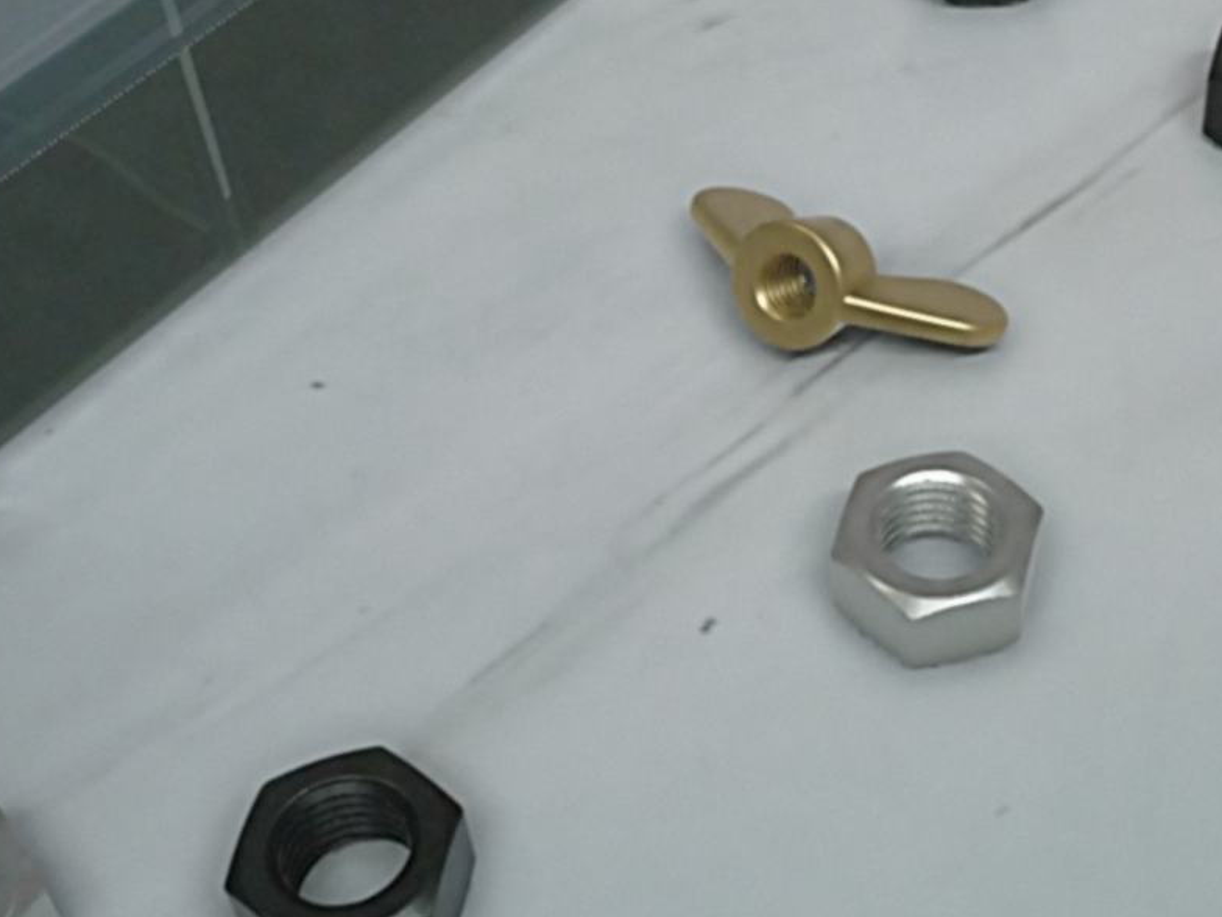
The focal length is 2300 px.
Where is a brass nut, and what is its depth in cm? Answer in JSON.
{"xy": [756, 253], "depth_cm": 30.6}
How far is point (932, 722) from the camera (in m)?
0.271
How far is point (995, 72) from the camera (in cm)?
35.2
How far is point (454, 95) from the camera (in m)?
0.354
